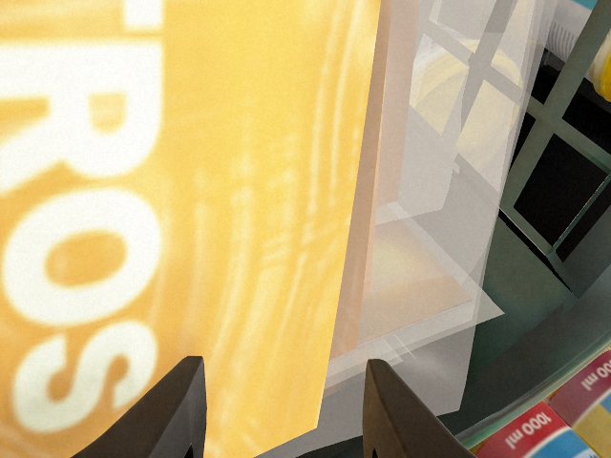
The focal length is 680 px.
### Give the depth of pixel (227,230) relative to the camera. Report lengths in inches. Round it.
approximately 5 inches

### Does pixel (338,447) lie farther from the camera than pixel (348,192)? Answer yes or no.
yes

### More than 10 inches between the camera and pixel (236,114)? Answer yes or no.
no

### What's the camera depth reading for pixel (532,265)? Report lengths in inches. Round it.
approximately 9 inches

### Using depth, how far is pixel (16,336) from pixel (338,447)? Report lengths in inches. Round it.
approximately 5 inches

